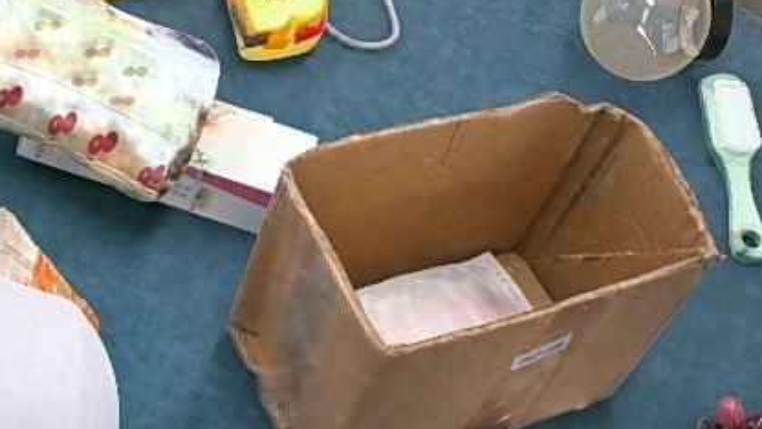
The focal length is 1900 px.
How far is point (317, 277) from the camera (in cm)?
106.3
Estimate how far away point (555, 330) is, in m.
1.092
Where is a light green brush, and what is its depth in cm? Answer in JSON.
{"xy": [735, 145], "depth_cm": 136.0}
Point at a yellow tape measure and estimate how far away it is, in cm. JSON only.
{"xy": [277, 0], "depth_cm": 130.3}
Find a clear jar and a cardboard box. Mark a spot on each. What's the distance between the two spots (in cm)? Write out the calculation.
Clear jar: at (625, 6), depth ≈ 134.5 cm
Cardboard box: at (574, 257), depth ≈ 122.5 cm
Gap across the image ≈ 18.8 cm
Depth gap = 134.5 - 122.5 = 12.0 cm
Straight-line distance = √(gap across the image² + depth gap²) = √(18.8² + 12.0²) = 22.3 cm
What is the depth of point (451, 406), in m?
1.110
